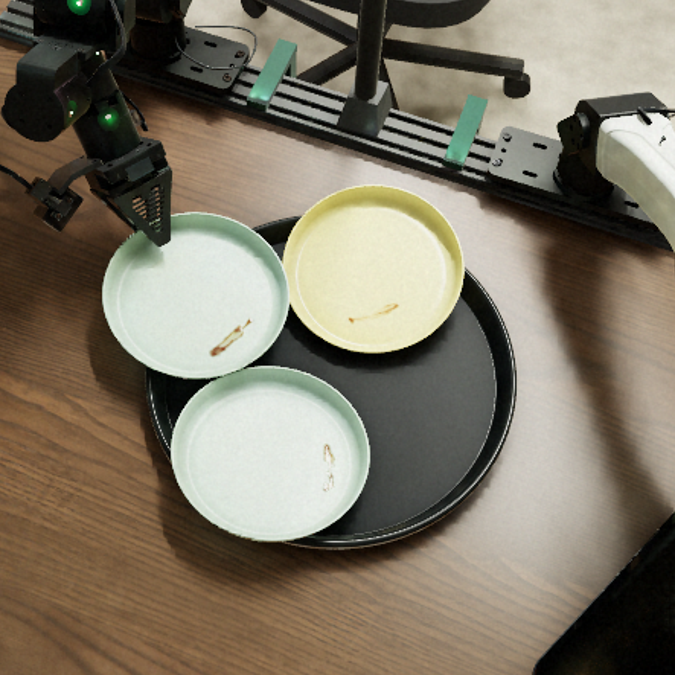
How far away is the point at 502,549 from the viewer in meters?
0.972

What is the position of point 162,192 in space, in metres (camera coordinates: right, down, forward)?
(-0.173, -0.143, 1.027)

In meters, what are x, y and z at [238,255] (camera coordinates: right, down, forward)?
(-0.103, -0.085, 1.082)

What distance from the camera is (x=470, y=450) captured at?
101.3cm

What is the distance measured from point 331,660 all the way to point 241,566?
11.7cm

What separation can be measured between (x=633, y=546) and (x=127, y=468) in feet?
1.575

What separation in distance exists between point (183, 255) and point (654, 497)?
52.1 cm

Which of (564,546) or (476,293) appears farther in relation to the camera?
(476,293)

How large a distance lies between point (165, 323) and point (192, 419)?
0.347 feet

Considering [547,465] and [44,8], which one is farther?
[547,465]

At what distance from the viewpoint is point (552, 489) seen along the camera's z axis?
3.283 ft

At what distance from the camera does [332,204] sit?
1.104 metres

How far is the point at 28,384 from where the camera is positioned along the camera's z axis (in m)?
1.033

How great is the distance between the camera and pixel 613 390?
3.452 feet

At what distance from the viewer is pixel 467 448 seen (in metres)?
1.014

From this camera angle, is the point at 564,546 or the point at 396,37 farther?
the point at 396,37

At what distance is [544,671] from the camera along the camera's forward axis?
0.916m
